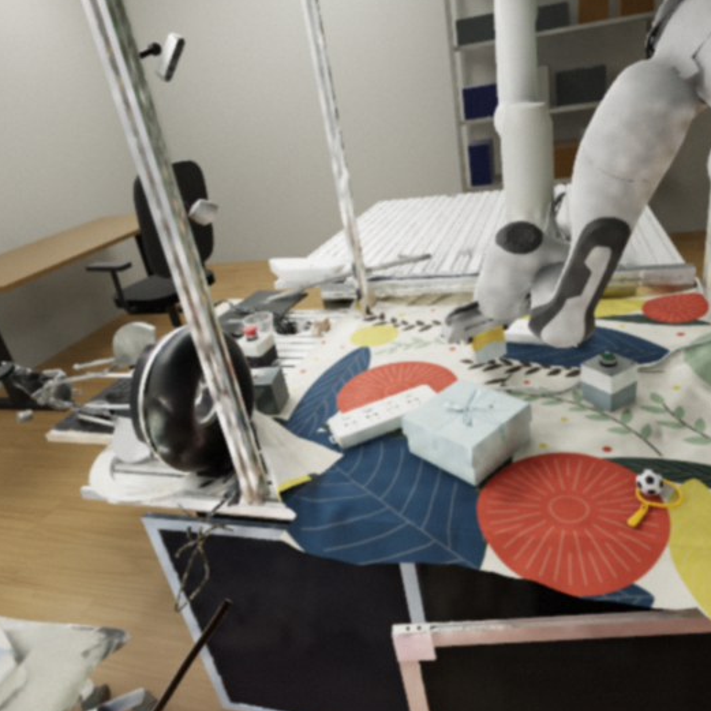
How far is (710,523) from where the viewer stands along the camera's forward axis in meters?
0.70

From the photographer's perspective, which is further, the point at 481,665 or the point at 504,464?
the point at 504,464

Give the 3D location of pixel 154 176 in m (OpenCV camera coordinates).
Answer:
(-0.244, -0.219, 0.689)

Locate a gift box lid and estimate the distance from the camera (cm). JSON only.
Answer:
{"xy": [456, 416], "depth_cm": 89.3}

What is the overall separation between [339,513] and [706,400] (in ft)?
2.08

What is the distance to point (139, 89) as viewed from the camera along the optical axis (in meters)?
0.66

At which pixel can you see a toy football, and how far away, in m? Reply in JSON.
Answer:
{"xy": [644, 481], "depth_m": 0.756}

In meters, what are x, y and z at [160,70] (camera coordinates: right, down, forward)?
(-0.381, -0.558, 1.093)

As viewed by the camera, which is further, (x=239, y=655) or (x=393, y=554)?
(x=239, y=655)

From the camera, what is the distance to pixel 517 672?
0.76 meters

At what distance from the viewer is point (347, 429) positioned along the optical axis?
1.00 meters

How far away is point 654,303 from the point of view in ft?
4.18

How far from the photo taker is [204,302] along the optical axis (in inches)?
30.14

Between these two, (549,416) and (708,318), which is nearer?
(549,416)

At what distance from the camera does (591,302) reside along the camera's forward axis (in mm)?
784

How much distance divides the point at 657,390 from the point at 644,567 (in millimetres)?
382

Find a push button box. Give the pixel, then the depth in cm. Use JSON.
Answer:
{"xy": [618, 377], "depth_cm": 92.1}

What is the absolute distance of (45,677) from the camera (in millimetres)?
1151

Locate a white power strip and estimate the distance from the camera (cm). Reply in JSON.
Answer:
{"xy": [375, 416], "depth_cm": 101.7}

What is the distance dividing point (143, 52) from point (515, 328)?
93.5cm

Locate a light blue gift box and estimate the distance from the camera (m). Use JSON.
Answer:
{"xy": [475, 474], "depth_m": 0.840}

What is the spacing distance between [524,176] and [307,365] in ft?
2.50
